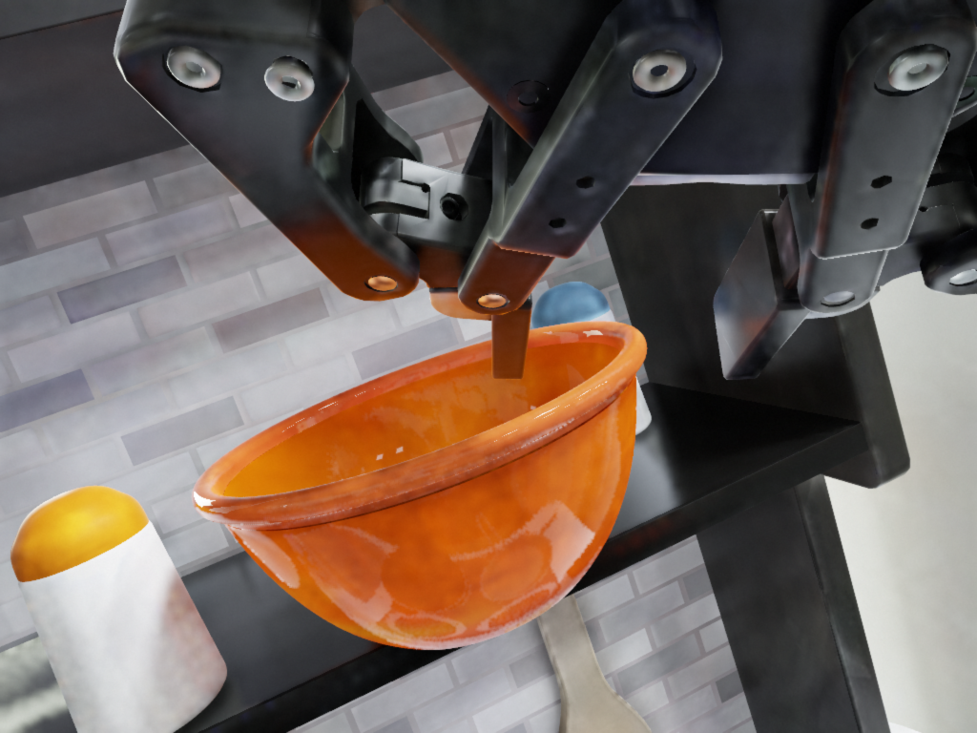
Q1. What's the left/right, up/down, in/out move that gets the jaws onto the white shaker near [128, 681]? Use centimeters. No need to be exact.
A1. left by 11, down by 7, forward by 2

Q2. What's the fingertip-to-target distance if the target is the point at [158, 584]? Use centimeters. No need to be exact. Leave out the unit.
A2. 12

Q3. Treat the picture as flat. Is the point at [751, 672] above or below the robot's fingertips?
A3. Below.

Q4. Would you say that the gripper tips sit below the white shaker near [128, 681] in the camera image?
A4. No.

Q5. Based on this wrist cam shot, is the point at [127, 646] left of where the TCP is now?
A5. Yes.

